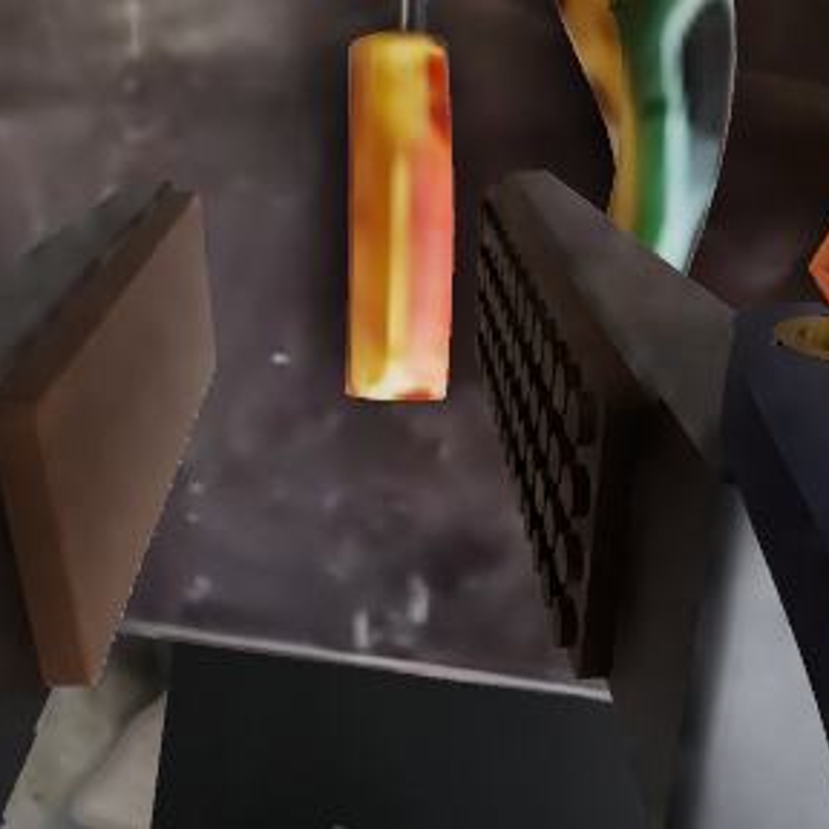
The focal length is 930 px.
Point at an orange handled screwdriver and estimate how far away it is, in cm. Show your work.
Pixel: (378, 102)
Opposite edges: (398, 399), (401, 31)
Size in pixels = √((401 - 398)² + (399 - 31)²) = 368 px
Physical size ≈ 6.7 cm
Depth = focal length × physical size / size in pixels = 930 × 6.7 / 368 = 16.9 cm
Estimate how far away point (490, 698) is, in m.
0.60
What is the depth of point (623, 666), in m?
0.05
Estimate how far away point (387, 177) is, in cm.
17.1
